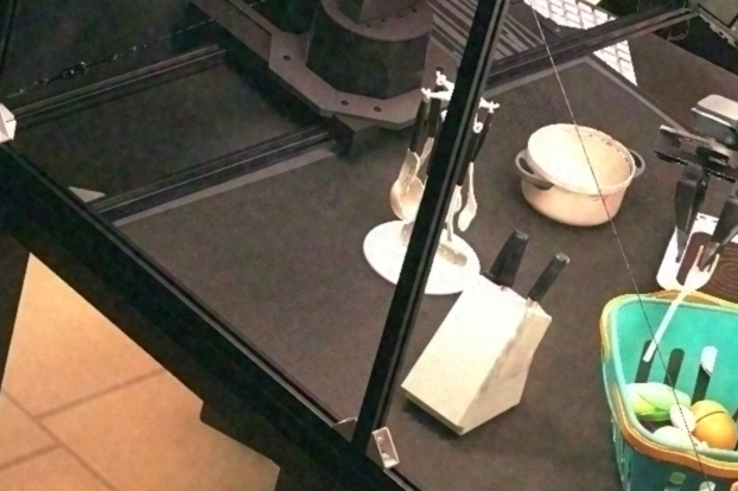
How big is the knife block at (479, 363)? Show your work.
Actual span ≈ 14.6 cm
Edges: (441, 421), (523, 298)
Apparent span = sqrt((523 - 441)^2 + (421 - 298)^2) = 148 px
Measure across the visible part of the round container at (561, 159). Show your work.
Actual span ≈ 11.6 cm
Edges: (528, 146), (621, 202)
Apparent span = sqrt((621 - 528)^2 + (202 - 146)^2) = 109 px
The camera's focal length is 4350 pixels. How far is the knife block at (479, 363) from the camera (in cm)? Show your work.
Depth = focal length * actual span / apparent span = 4350 * 14.6 / 148 = 429.1 cm
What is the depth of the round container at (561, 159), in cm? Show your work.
Depth = focal length * actual span / apparent span = 4350 * 11.6 / 109 = 462.9 cm
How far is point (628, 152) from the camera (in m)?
4.64
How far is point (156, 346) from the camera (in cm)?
440.6
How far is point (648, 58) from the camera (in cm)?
541.2
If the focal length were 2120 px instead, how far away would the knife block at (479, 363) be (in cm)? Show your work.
Depth = focal length * actual span / apparent span = 2120 * 14.6 / 148 = 209.1 cm
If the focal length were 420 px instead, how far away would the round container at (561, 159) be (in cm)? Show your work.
Depth = focal length * actual span / apparent span = 420 * 11.6 / 109 = 44.7 cm
